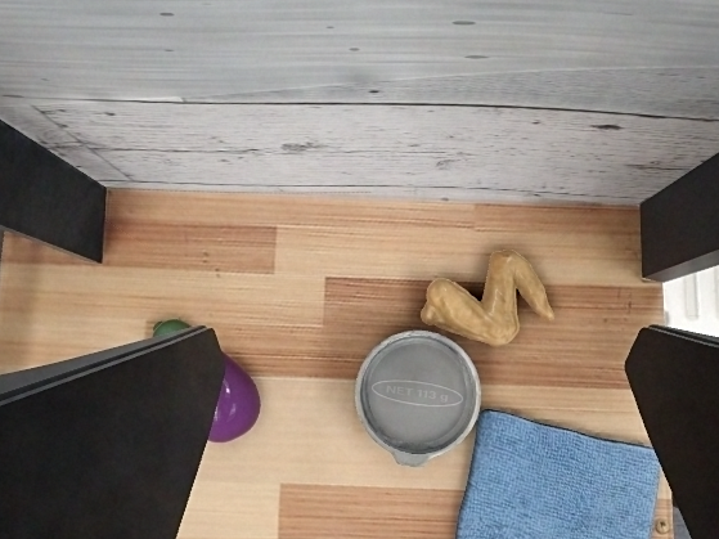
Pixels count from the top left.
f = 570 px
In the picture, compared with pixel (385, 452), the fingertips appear higher.
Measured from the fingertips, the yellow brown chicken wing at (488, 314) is 22 centimeters away.
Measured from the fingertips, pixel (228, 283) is 26 centimeters away.
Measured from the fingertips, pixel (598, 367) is 26 centimeters away.
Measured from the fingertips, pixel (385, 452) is 24 centimeters away.
